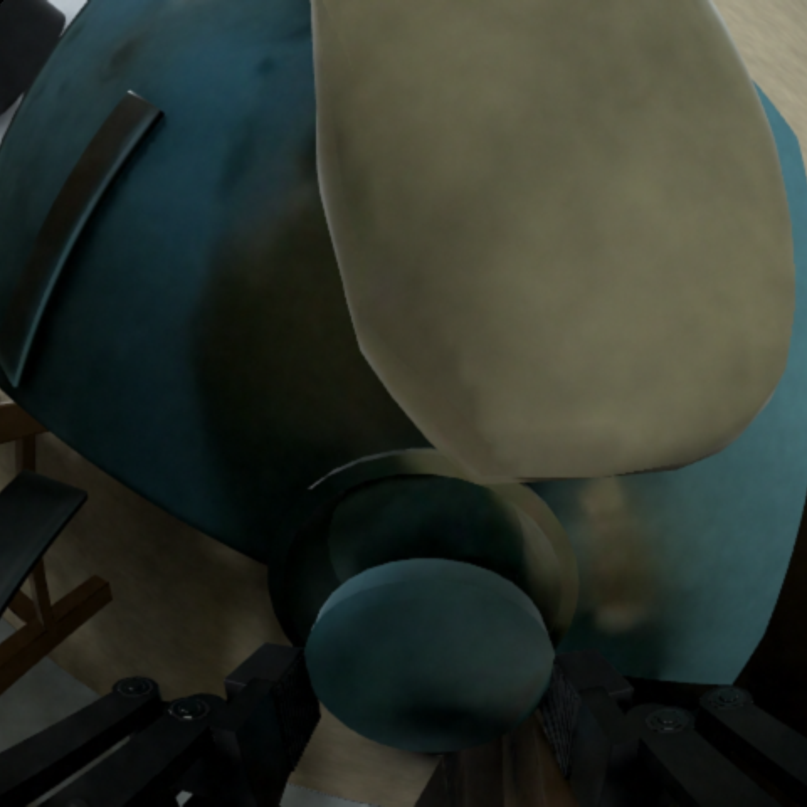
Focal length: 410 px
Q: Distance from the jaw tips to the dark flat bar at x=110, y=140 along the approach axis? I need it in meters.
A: about 0.008 m
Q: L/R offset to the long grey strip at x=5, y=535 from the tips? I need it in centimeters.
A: left by 15.0 cm
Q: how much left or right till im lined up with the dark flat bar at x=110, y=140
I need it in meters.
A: left by 0.116 m
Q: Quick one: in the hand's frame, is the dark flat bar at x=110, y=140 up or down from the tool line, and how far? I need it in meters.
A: up by 0.149 m
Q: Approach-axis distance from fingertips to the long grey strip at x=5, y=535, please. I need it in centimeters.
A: about 1.6 cm
